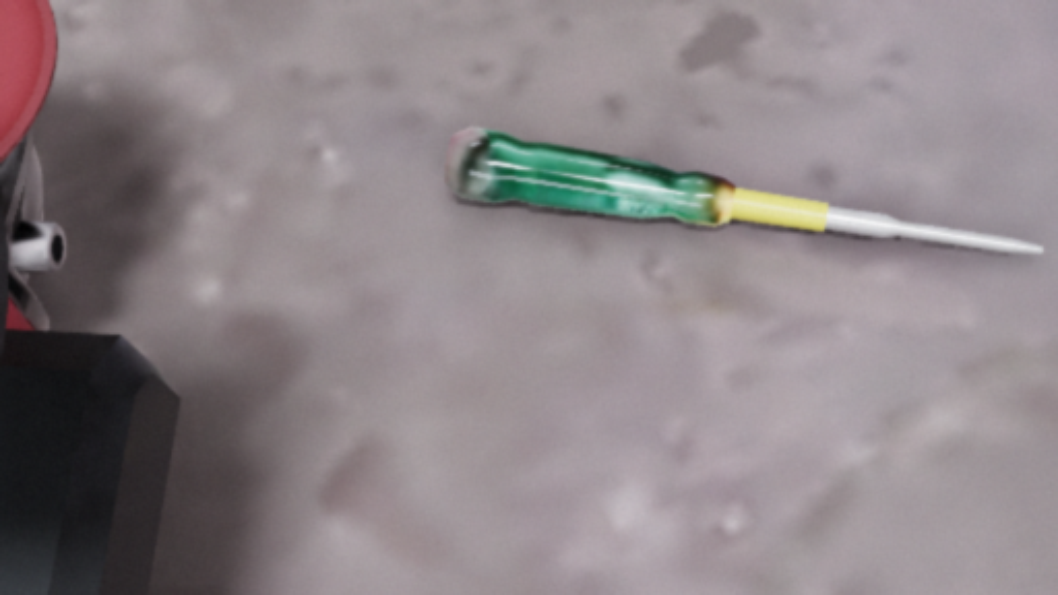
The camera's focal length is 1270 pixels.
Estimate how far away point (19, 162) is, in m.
0.308
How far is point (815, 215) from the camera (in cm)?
36.6
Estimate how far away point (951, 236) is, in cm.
36.3
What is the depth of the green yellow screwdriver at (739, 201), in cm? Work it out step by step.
True span ≈ 17.1 cm
Edges: (446, 159), (1037, 244)
Span in the image = √((1037 − 446)² + (244 − 159)²) = 597 px
Distance = focal length × true span ÷ span in the image = 1270 × 17.1 ÷ 597 = 36.4 cm
